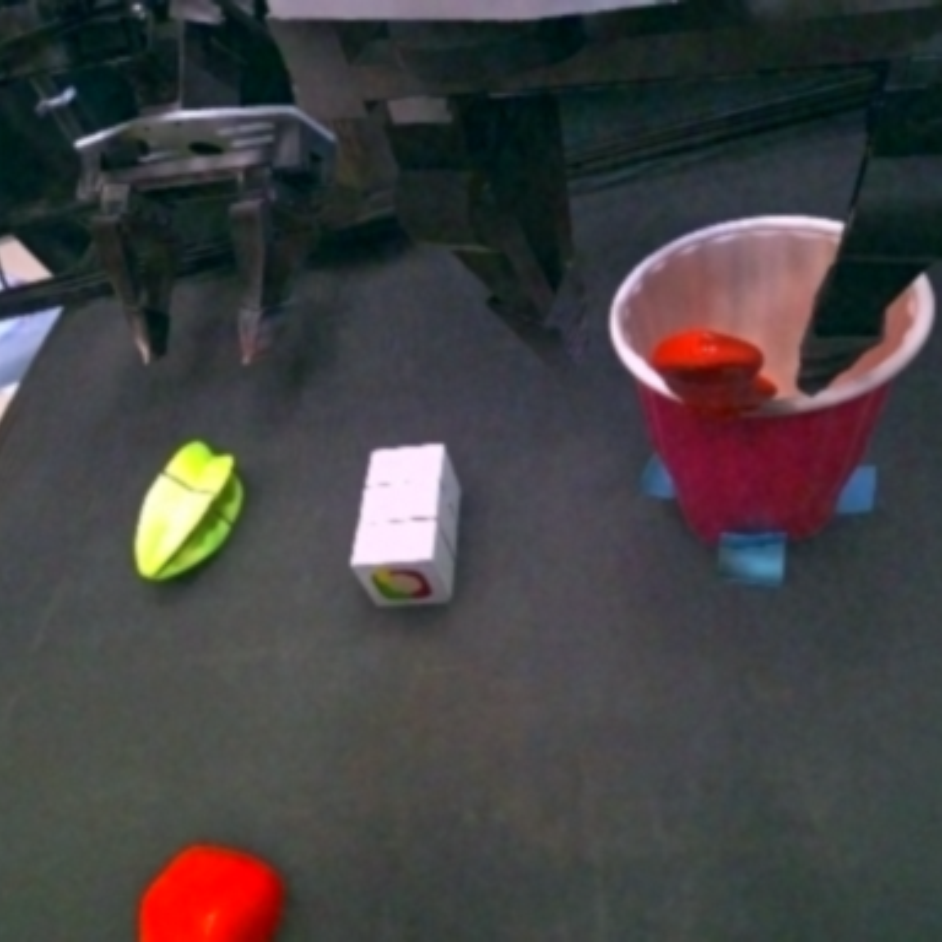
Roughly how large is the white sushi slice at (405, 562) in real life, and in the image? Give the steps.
Physical size ≈ 4.9 cm
Endpoints: (351, 566), (453, 560)
Size in pixels = √((453 − 351)² + (566 − 560)²) = 102 px
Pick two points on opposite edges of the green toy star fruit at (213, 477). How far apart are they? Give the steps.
Physical size ≈ 4.5 cm
Endpoints: (179, 451), (242, 500)
Size in pixels = √((242 − 179)² + (500 − 451)²) = 80 px
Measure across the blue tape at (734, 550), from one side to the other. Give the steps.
Physical size ≈ 2.1 cm
Endpoints: (749, 583), (753, 534)
Size in pixels = √((753 − 749)² + (583 − 534)²) = 49 px
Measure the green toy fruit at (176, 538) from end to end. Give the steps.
Physical size ≈ 4.7 cm
Endpoints: (161, 578), (195, 493)
Size in pixels = √((195 − 161)² + (578 − 493)²) = 92 px
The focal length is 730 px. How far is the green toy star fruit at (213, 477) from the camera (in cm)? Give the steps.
Distance from the camera = focal length × physical size / size in pixels = 730 × 4.5 / 80 = 41.1 cm
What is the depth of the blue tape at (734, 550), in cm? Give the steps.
Distance from the camera = focal length × physical size / size in pixels = 730 × 2.1 / 49 = 31.3 cm
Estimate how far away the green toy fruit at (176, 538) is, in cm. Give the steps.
Distance from the camera = focal length × physical size / size in pixels = 730 × 4.7 / 92 = 37.3 cm
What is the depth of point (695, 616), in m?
0.30
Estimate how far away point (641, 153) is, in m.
0.53
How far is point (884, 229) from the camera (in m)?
0.12
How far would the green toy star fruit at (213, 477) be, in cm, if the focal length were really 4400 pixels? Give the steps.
Distance from the camera = focal length × physical size / size in pixels = 4400 × 4.5 / 80 = 247.5 cm
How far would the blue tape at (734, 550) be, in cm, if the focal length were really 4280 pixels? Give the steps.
Distance from the camera = focal length × physical size / size in pixels = 4280 × 2.1 / 49 = 183.4 cm
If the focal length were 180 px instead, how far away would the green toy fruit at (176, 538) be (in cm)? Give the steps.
Distance from the camera = focal length × physical size / size in pixels = 180 × 4.7 / 92 = 9.2 cm
